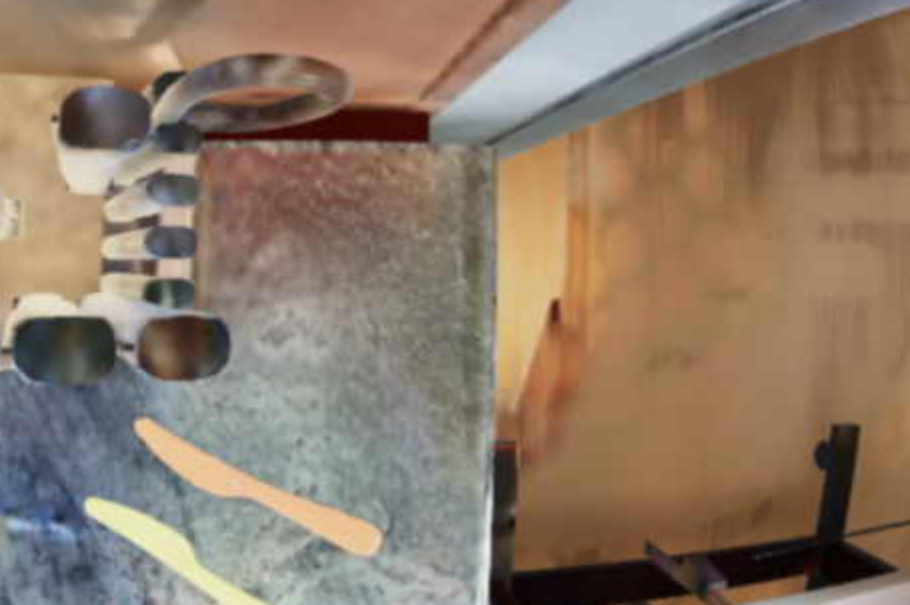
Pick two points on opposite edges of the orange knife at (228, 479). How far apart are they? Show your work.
Real size ≈ 16.6 cm
Edge pixels: (140, 437), (376, 549)
Size in pixels = sqrt((376 - 140)^2 + (549 - 437)^2) = 261 px
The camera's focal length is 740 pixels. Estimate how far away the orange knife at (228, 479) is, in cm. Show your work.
Distance from the camera = focal length * real size / size in pixels = 740 * 16.6 / 261 = 47.1 cm
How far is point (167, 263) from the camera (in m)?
0.34
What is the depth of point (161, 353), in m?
0.15
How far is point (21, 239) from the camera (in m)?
0.23
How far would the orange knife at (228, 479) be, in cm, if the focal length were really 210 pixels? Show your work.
Distance from the camera = focal length * real size / size in pixels = 210 * 16.6 / 261 = 13.4 cm
